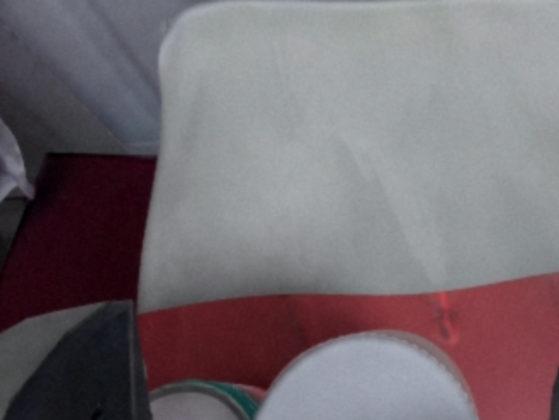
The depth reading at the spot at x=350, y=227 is 305 millimetres.
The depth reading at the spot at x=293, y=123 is 340 millimetres.
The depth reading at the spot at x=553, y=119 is 302 millimetres.
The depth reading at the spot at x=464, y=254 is 283 millimetres.
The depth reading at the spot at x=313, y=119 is 337 millimetres.
